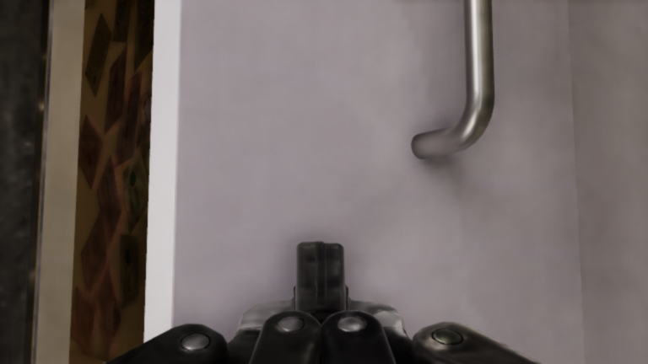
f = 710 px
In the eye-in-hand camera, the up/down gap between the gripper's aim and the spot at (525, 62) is 37 millimeters up.
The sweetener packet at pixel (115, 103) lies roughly 409 millimeters from the fingertips.
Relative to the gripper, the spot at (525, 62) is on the right.
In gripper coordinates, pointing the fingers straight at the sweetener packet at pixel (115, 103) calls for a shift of 161 millimeters left and 57 millimeters down.
